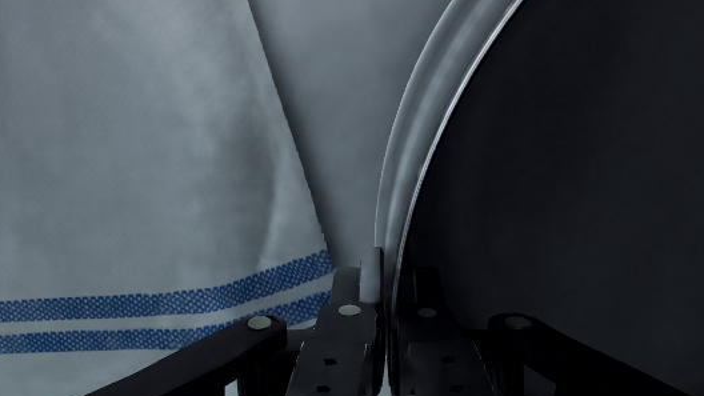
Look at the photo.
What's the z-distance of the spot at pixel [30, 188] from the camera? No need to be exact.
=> 28 cm
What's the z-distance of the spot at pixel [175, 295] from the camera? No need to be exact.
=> 30 cm
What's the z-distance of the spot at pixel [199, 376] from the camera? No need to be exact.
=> 14 cm
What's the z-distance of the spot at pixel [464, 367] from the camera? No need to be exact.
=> 14 cm
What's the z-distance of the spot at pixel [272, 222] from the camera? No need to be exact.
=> 28 cm
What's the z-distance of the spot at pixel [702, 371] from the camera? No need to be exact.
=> 29 cm
